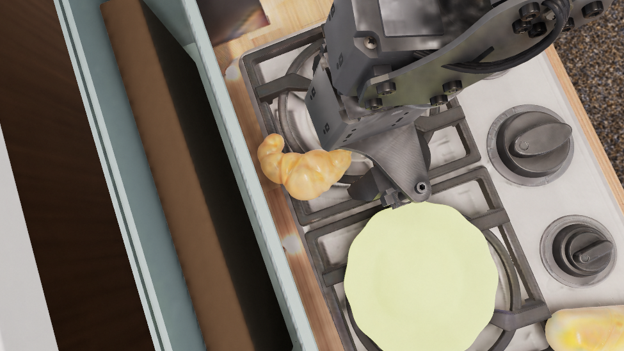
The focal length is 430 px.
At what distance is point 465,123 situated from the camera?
30.3 centimetres

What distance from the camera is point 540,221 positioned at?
0.986 feet

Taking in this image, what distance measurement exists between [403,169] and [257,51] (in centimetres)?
17.7

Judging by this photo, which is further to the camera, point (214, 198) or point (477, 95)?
point (477, 95)

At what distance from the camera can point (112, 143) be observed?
0.170 m

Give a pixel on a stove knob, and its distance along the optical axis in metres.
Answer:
(548, 144), 0.285 metres

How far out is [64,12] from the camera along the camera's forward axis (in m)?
0.179

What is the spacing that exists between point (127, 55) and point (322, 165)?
0.426 ft

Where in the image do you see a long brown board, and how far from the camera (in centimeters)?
(205, 253), 18.9 centimeters

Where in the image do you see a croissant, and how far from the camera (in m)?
[299, 168], 0.277 m

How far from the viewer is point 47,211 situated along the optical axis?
347 mm

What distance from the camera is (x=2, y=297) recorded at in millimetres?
99

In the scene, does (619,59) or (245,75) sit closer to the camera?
(245,75)

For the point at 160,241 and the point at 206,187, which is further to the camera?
the point at 206,187

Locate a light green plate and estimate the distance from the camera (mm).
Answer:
(444,298), 279 mm

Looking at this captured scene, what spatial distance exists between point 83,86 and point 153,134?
36mm

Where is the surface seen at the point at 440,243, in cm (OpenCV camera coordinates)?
(8.4, 4.4, 28.1)

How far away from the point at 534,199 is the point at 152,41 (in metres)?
0.265

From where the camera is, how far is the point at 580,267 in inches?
11.07

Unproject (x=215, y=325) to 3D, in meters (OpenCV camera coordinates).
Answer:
(-0.042, 0.064, 0.185)

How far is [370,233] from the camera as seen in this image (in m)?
0.280
